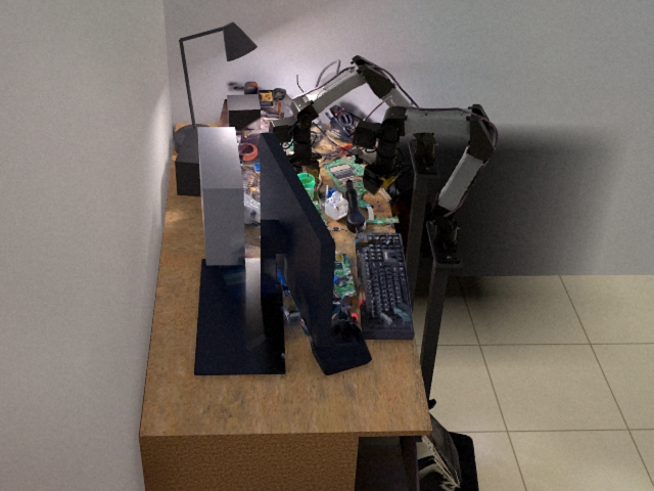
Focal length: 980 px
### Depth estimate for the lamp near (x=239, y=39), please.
Around 2.91 meters

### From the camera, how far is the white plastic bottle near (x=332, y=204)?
Around 2.96 meters

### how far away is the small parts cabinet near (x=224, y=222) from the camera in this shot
Around 2.69 meters

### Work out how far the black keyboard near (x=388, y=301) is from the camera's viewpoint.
Around 2.65 meters

